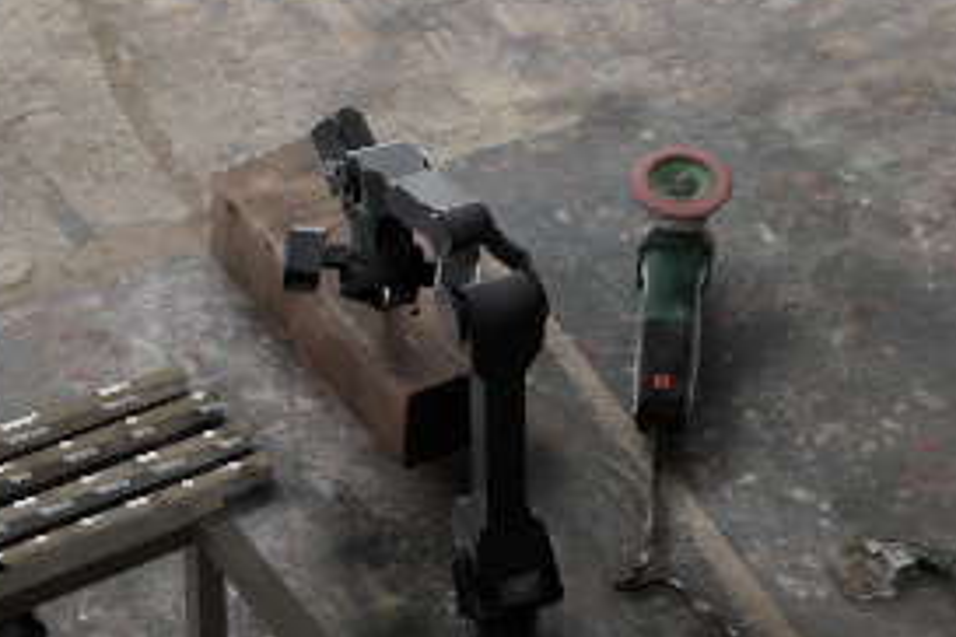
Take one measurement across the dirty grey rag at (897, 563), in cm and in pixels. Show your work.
Real size ≈ 10.7 cm
Opposite edges: (833, 570), (944, 558)
Size in the image = sqrt((944 - 833)^2 + (570 - 558)^2) = 112 px
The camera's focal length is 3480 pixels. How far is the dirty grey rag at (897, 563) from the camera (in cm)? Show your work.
Distance = focal length * real size / size in the image = 3480 * 10.7 / 112 = 332.5 cm
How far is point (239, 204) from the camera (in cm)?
350.1
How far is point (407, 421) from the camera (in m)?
3.315
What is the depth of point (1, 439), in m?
3.342
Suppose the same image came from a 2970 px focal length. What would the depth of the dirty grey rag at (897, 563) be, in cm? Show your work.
Distance = focal length * real size / size in the image = 2970 * 10.7 / 112 = 283.7 cm
